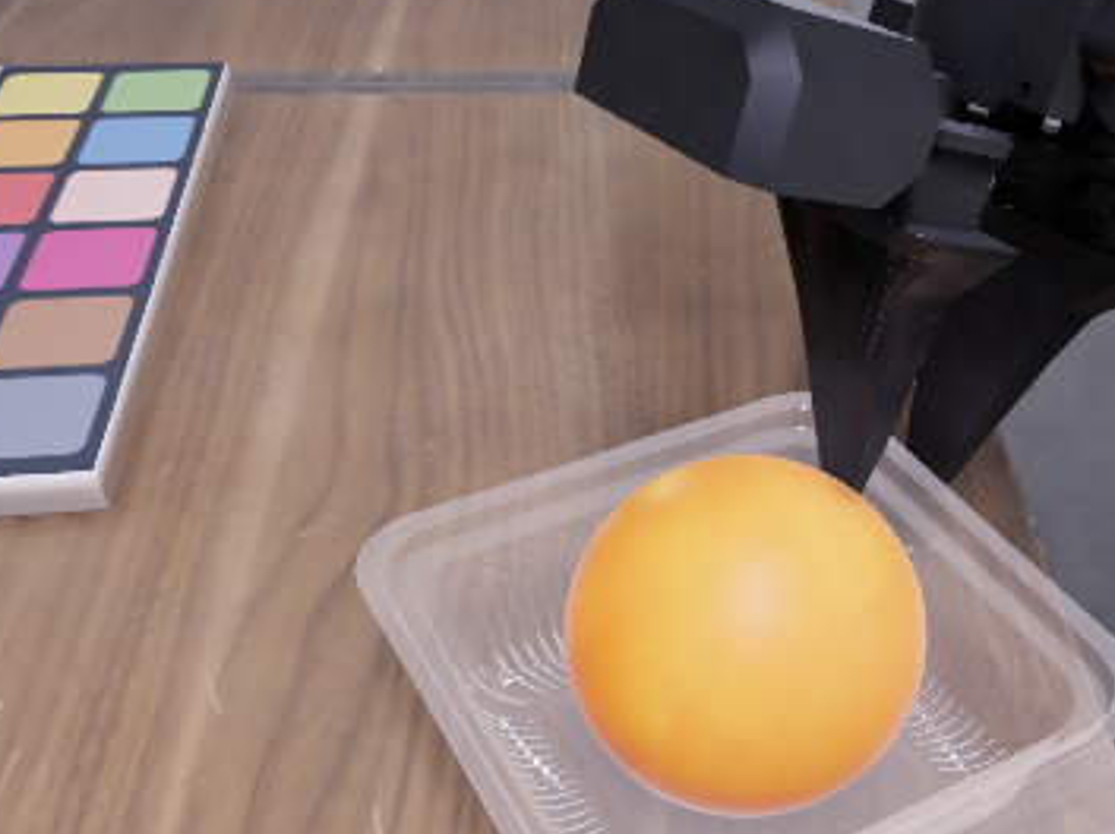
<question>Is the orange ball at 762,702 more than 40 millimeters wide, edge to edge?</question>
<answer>yes</answer>
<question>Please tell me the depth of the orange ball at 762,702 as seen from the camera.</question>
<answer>246 millimeters</answer>
